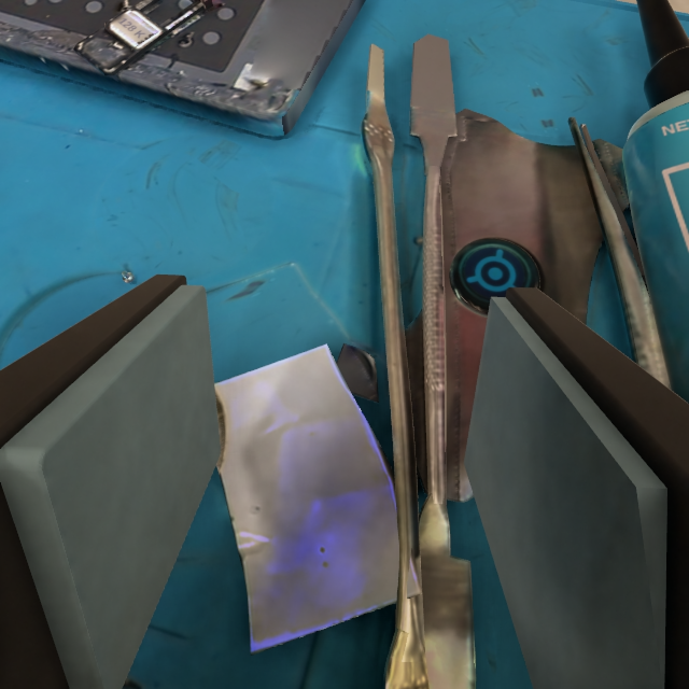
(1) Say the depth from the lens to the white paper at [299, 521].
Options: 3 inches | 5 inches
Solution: 3 inches
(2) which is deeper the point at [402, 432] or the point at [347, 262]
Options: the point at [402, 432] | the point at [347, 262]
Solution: the point at [347, 262]
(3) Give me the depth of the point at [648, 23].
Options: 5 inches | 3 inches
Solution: 5 inches
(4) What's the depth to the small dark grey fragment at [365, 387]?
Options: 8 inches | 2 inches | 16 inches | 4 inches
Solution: 4 inches
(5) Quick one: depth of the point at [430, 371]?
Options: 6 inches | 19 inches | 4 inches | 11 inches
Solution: 4 inches
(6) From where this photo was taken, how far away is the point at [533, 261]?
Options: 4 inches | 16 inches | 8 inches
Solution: 4 inches
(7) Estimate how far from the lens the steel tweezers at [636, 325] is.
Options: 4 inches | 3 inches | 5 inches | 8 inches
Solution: 4 inches
